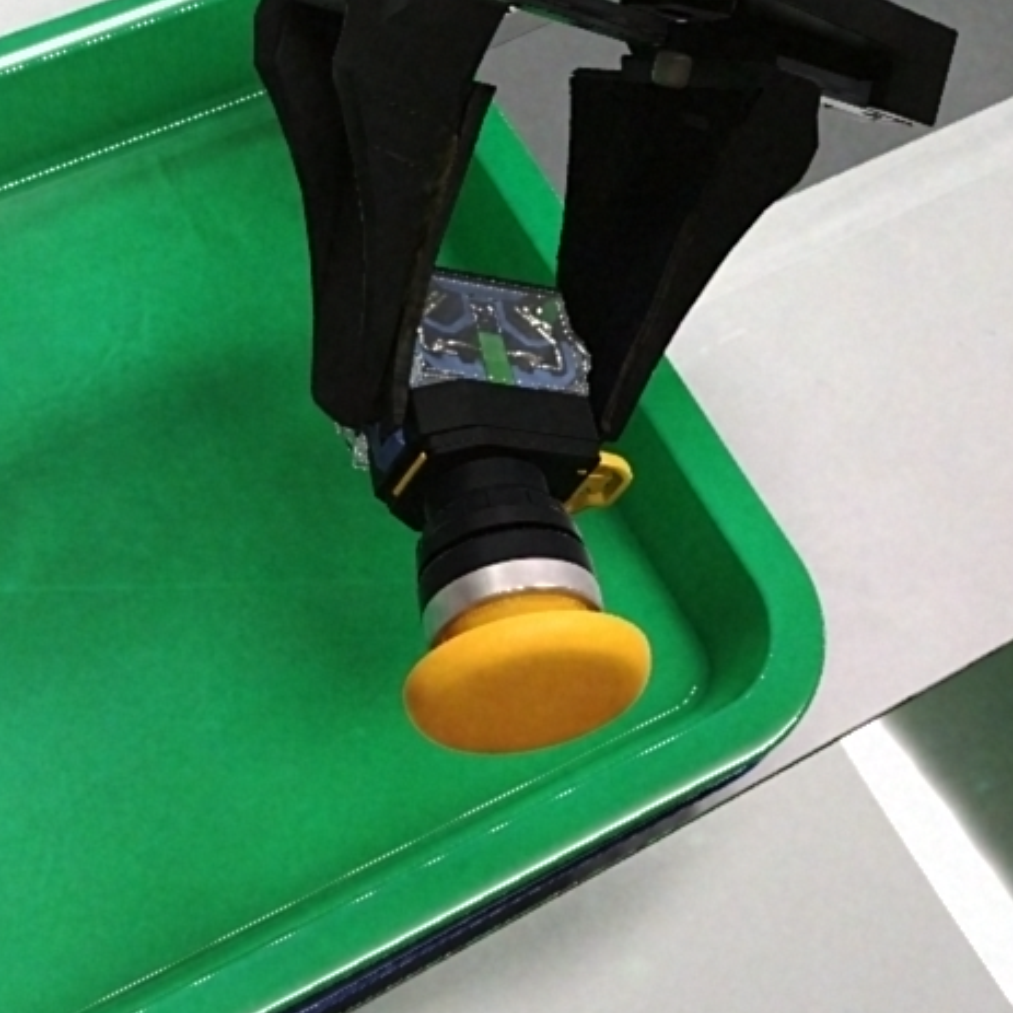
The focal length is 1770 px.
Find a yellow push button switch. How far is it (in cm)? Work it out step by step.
Position in the image: (491, 421)
Opposite edges: (411, 527), (629, 473)
Size in pixels = √((629 - 411)² + (527 - 473)²) = 225 px
True size ≈ 3.7 cm
Distance from the camera = focal length · true size / size in pixels = 1770 · 3.7 / 225 = 29.1 cm
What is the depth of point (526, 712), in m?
0.266
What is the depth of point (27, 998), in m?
0.373
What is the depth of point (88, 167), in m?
0.476
